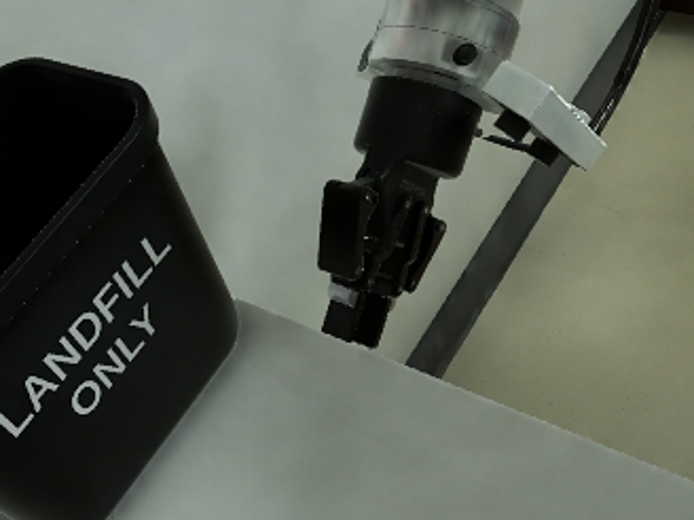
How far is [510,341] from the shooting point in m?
1.456

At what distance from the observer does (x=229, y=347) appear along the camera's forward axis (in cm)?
46.5

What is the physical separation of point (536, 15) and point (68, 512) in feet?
3.795

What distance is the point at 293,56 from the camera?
0.892 meters

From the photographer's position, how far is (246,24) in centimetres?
82.0

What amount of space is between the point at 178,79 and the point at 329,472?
0.462 m

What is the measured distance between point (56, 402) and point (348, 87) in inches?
27.21

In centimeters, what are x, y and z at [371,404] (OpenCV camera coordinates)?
(1.2, 7.5, 43.6)

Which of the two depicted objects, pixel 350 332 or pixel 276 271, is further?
pixel 276 271

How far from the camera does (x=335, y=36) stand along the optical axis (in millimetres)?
944

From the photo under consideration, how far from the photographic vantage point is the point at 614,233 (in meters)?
1.543

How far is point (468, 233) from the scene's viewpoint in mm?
1387

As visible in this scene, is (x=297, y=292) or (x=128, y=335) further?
(x=297, y=292)

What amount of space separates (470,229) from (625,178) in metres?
0.390

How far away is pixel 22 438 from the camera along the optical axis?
0.354 metres

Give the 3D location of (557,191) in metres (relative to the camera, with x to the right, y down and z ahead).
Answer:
(0.384, -0.125, 1.635)
